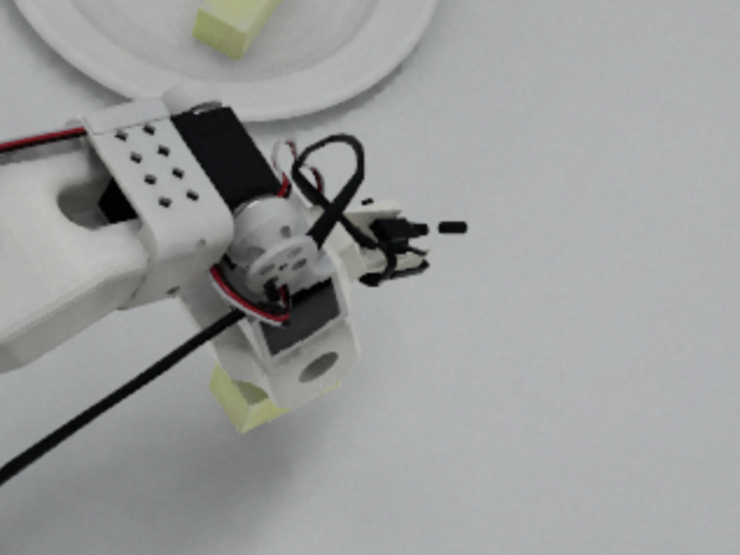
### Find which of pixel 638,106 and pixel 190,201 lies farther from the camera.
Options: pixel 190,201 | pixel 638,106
pixel 638,106

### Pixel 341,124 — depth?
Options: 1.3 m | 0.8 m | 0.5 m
1.3 m

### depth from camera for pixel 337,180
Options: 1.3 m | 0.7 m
1.3 m

